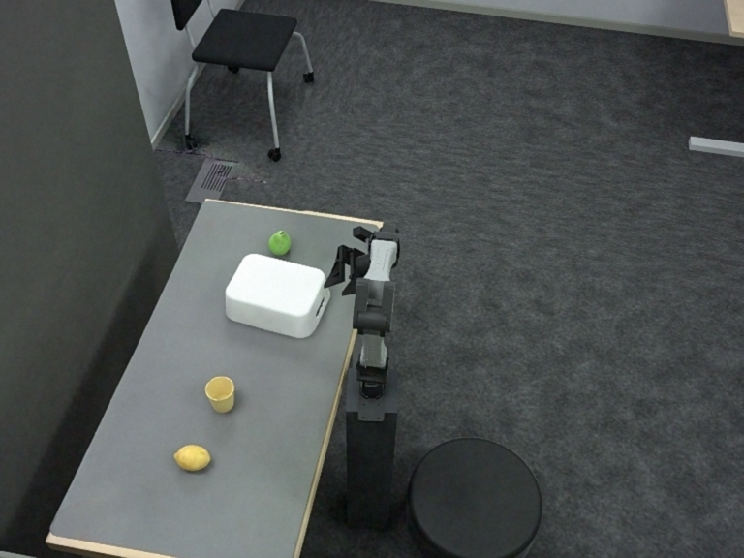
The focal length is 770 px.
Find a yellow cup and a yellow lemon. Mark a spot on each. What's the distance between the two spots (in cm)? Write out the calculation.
Yellow cup: pixel (217, 394), depth ≈ 208.6 cm
Yellow lemon: pixel (201, 458), depth ≈ 192.3 cm
Offset in the image plane ≈ 13.5 cm
Depth offset = 208.6 - 192.3 = 16.3 cm
Distance = sqrt(offset in the image plane^2 + depth offset^2) = sqrt(13.5^2 + 16.3^2) = 21.2 cm
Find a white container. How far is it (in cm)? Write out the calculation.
Location: (278, 309)
Opposite edges: (229, 283), (325, 307)
Apparent size = sqrt((325 - 229)^2 + (307 - 283)^2) = 99 px
Actual size ≈ 29.0 cm
Distance = focal length * actual size / apparent size = 770 * 29.0 / 99 = 225.6 cm
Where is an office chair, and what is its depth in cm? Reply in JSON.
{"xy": [255, 55], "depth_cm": 370.2}
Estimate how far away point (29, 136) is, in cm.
185.9
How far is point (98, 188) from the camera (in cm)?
225.0
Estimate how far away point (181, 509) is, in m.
1.89
